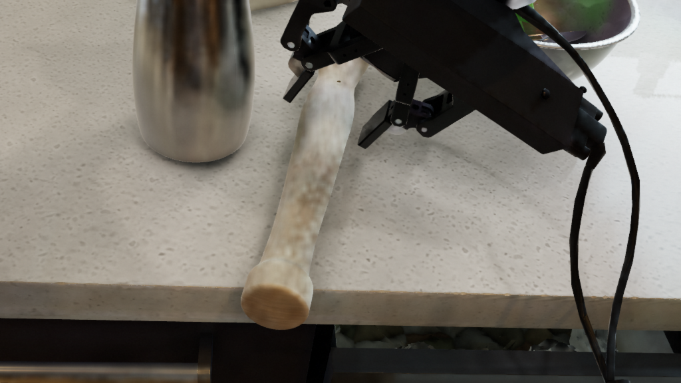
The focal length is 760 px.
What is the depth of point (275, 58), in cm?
66.3
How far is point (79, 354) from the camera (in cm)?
53.6
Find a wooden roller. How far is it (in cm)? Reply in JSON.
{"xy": [316, 167], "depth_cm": 50.9}
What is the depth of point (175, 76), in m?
0.493
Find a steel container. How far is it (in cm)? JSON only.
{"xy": [199, 90], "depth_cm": 50.1}
